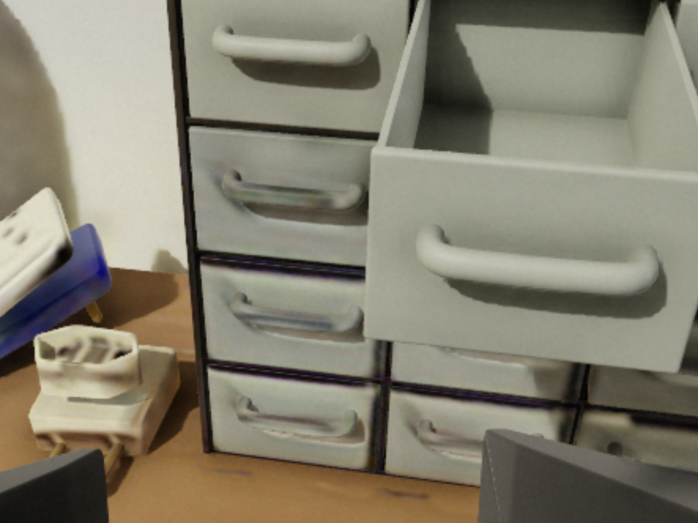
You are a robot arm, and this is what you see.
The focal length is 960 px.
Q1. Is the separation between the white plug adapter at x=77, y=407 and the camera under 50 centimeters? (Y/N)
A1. Y.

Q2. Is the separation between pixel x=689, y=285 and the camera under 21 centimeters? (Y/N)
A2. Y.

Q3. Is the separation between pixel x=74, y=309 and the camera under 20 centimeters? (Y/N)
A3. N.

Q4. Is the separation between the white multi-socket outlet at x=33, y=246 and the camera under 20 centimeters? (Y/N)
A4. N.

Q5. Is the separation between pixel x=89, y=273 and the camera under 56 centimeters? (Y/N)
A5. Y.

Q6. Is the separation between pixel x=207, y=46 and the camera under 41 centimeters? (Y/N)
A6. Y.

